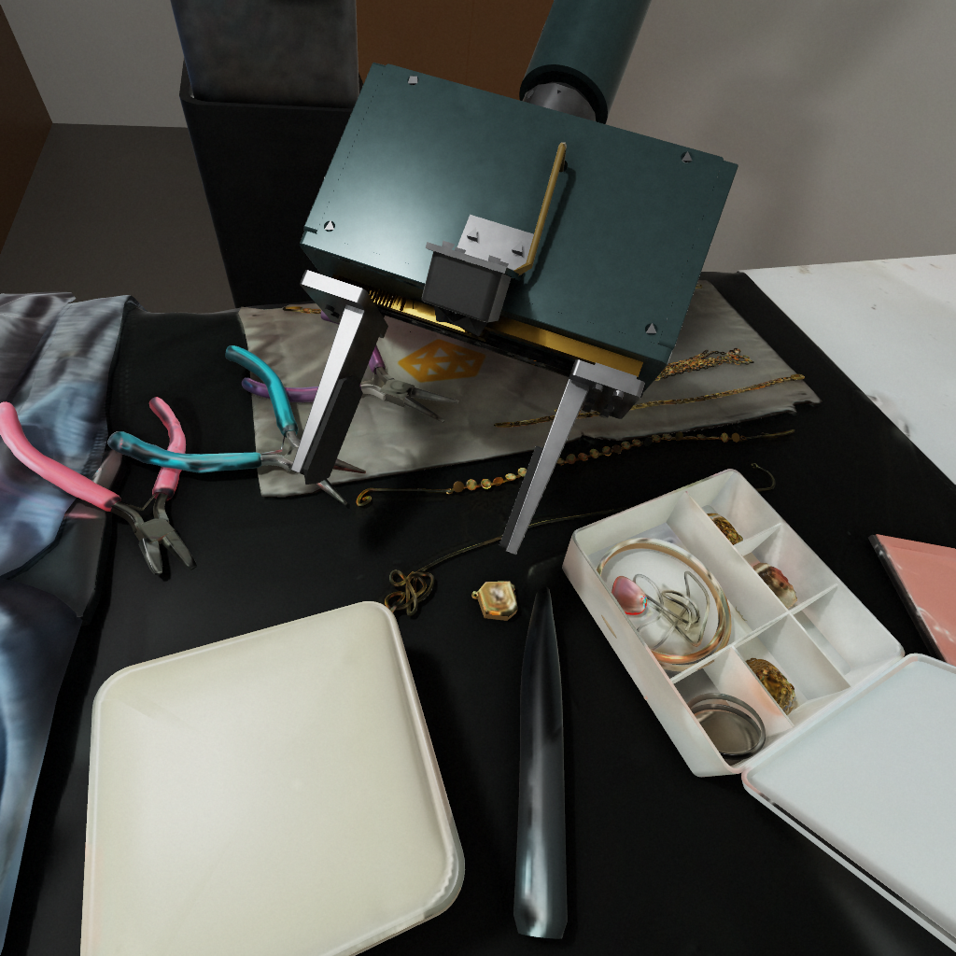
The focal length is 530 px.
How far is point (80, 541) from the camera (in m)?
0.232
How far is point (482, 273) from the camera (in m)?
0.169
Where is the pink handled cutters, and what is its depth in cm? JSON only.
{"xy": [10, 424], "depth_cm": 23.3}
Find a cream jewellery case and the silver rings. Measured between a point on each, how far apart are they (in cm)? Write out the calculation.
Cream jewellery case: at (342, 804), depth: about 15.7 cm
Silver rings: at (742, 739), depth: about 21.6 cm
Gap in the image plane: about 14.9 cm
Depth gap = 21.6 - 15.7 = 5.9 cm
Total distance = sqrt(gap in the image plane^2 + depth gap^2) = sqrt(14.9^2 + 5.9^2) = 16.0 cm
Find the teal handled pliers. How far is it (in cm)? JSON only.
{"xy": [124, 442], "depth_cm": 25.8}
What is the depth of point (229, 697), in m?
0.170
